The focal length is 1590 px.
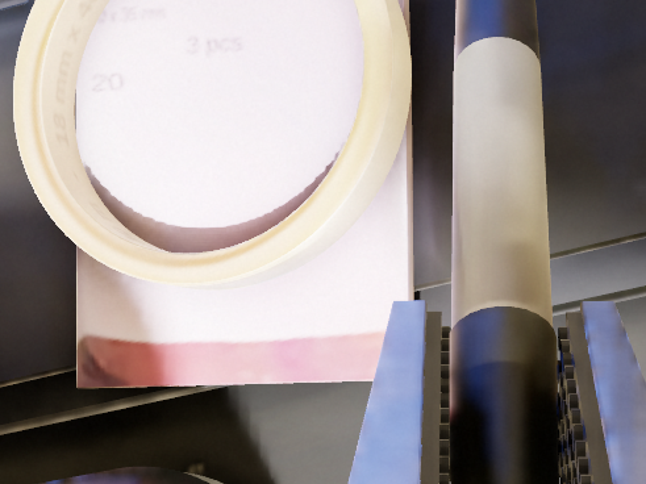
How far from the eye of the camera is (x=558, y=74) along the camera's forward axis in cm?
38.0

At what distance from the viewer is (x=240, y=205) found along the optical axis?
392 mm

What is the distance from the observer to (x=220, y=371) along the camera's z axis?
389 millimetres

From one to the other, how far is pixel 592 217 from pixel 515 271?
0.518ft

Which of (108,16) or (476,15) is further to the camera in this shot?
(108,16)

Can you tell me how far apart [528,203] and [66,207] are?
0.575 feet

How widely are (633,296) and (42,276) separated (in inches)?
5.89

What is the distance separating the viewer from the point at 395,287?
38.0 cm

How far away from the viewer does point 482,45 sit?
0.257 m

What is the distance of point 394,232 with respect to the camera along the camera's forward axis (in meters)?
0.381

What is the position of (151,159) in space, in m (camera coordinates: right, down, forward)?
(-0.042, -0.020, 0.399)

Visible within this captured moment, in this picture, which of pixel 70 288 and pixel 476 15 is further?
pixel 70 288

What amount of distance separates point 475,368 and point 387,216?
6.80 inches

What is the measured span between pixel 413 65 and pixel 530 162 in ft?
0.506

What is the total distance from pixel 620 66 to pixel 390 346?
20.0 cm

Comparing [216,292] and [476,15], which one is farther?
[216,292]

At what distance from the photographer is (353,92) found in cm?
38.7

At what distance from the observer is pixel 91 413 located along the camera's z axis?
1.407 ft

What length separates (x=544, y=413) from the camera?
206 mm

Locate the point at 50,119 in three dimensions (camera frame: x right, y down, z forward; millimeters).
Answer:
(-65, -29, 390)

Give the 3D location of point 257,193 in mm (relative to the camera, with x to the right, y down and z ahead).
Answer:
(-16, -12, 391)
